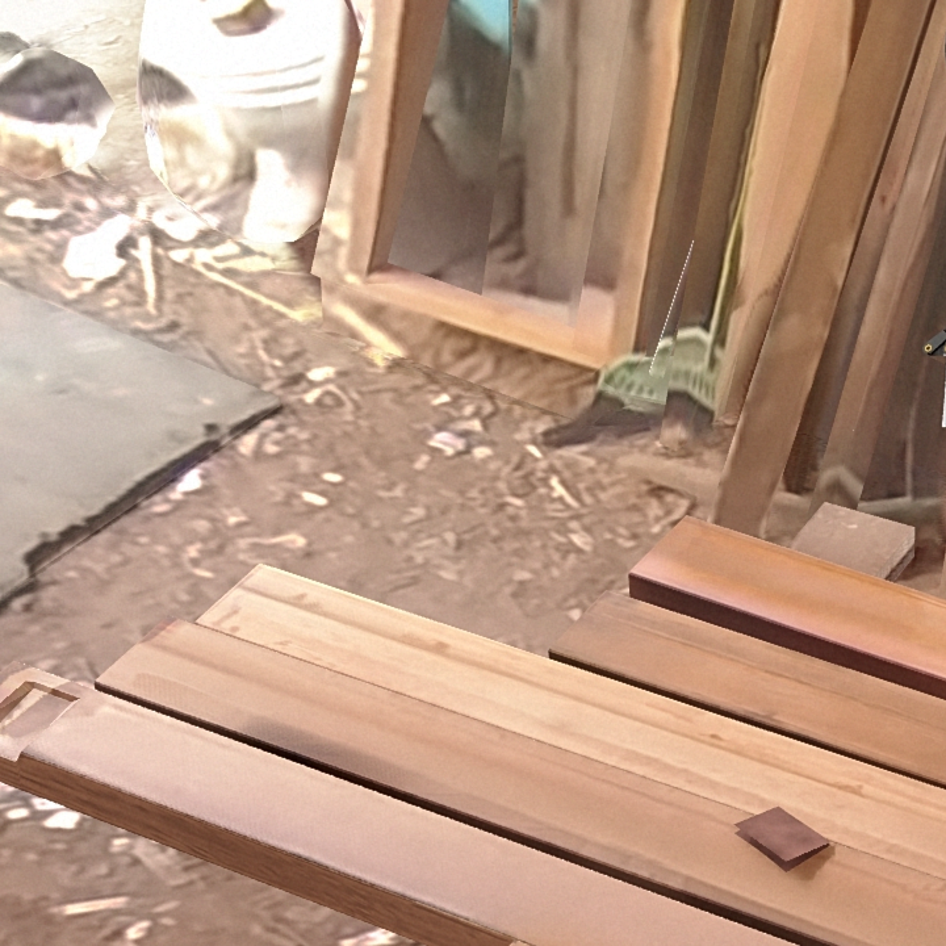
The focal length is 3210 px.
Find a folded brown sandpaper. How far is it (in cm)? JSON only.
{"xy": [767, 828], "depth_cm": 260.4}
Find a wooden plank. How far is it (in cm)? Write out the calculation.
Location: (179, 769)
Edges: (358, 919), (401, 801)
Size in pixels = sqrt((401 - 358)^2 + (919 - 801)^2) = 126 px
Real size ≈ 10.6 cm
Distance from the camera = focal length * real size / size in pixels = 3210 * 10.6 / 126 = 270.0 cm
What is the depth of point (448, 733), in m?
2.719
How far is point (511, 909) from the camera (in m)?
2.541
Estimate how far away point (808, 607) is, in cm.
285.4
